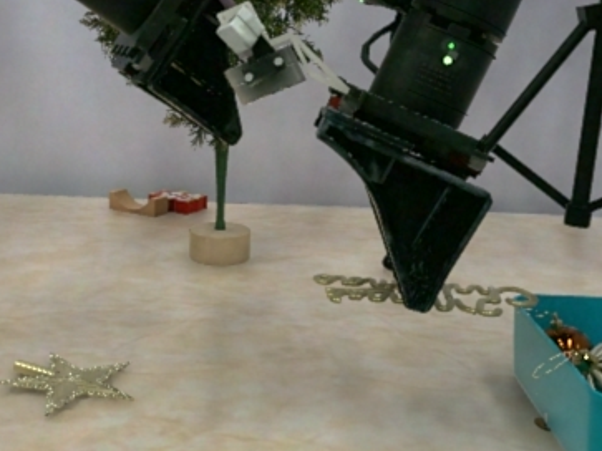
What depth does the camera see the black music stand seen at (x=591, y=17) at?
That's 84.6 cm.
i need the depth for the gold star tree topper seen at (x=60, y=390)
56.6 cm, roughly.
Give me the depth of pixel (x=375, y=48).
Looks like 110.0 cm.
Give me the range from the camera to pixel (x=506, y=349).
Maybe 68.8 cm.
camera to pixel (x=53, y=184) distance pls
115.0 cm, roughly.
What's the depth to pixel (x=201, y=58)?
It's roughly 58.9 cm from the lens.
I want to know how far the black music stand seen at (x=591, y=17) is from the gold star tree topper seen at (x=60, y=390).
I'd say 60.0 cm.
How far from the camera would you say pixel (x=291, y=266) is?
Somewhere near 87.9 cm.
